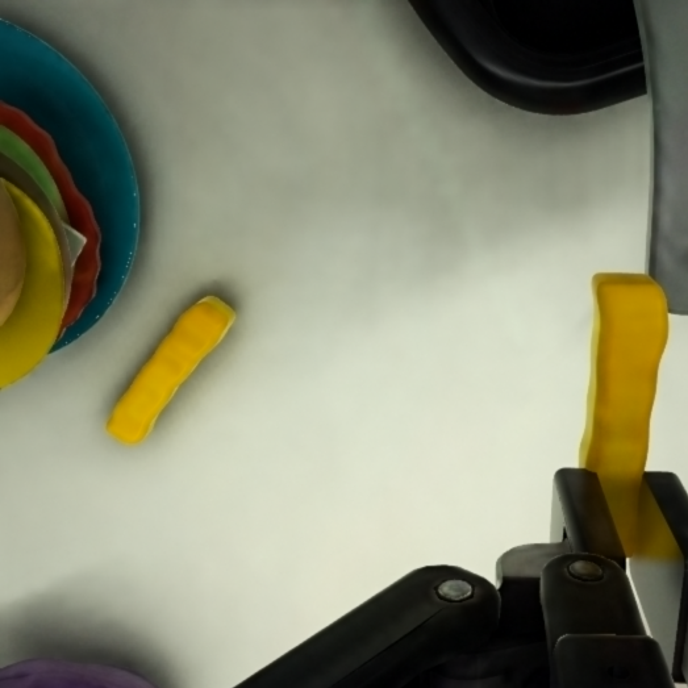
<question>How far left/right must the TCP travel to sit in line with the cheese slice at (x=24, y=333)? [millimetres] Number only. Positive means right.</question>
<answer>-140</answer>
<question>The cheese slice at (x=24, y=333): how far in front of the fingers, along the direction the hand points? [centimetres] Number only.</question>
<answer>7.0</answer>
